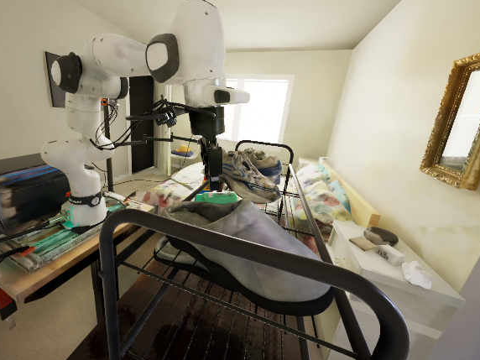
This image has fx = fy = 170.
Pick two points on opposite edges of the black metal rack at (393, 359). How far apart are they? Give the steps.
Real span ~ 28.5 cm
Edges: (102, 284), (374, 284)
Span in the image = 374 - 102 = 272 px
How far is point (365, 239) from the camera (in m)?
1.012
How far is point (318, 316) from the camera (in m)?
1.172
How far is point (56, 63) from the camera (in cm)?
50.2
